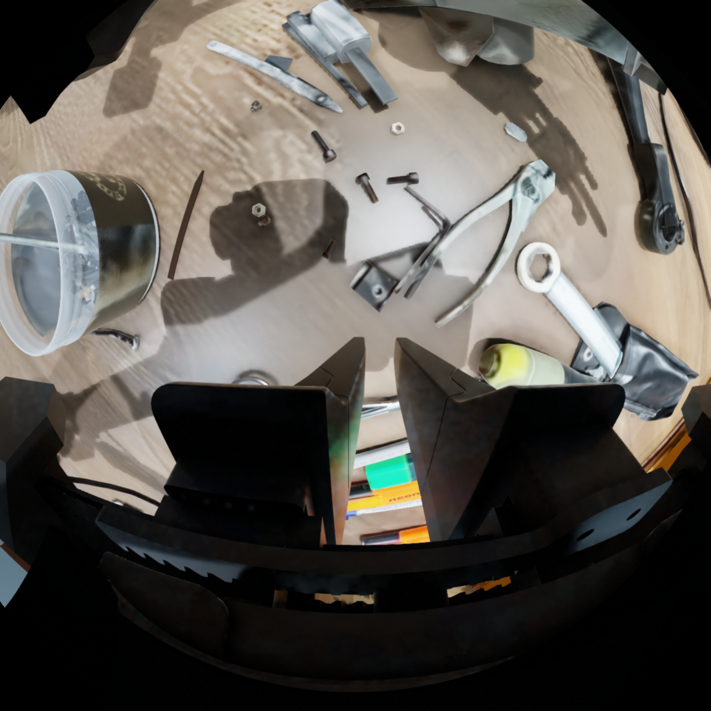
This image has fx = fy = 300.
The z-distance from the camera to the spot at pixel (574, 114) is 11.5 centimeters.
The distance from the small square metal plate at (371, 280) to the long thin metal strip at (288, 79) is 13.1 centimeters.
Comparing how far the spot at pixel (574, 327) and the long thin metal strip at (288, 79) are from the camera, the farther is the spot at pixel (574, 327).
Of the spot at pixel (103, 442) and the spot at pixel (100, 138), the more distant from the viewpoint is the spot at pixel (103, 442).
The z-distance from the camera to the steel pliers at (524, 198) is 13.5 centimeters.
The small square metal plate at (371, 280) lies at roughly 16.2 centimeters from the camera.
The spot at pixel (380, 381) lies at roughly 19.2 centimeters from the camera.
